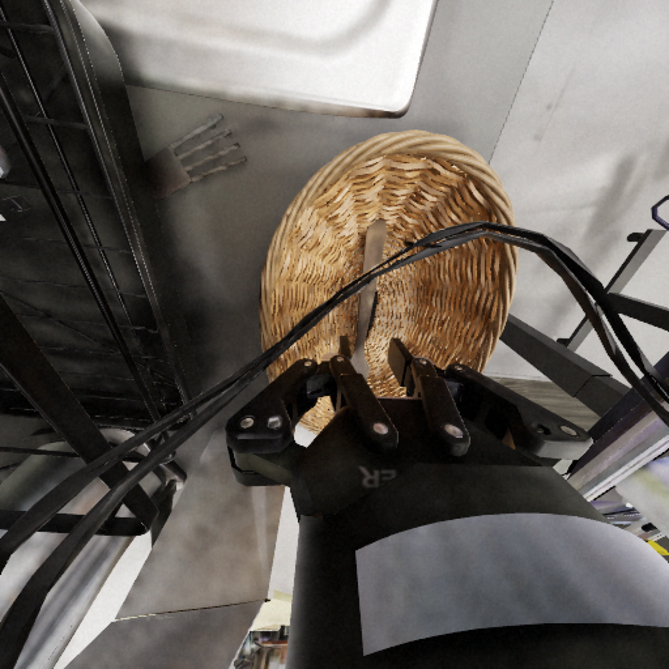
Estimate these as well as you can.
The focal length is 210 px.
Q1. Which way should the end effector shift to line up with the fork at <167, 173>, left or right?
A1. left

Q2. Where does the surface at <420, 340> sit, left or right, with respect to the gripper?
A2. right

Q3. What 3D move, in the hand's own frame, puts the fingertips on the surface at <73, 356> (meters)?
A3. 0.284 m to the left, 0.025 m down and 0.034 m forward

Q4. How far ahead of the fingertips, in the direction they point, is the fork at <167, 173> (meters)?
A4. 0.017 m

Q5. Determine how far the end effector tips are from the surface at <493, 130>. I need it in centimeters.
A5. 16.0 cm

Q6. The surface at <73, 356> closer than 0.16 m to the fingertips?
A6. no

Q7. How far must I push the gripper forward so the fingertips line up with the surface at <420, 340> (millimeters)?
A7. 23 mm

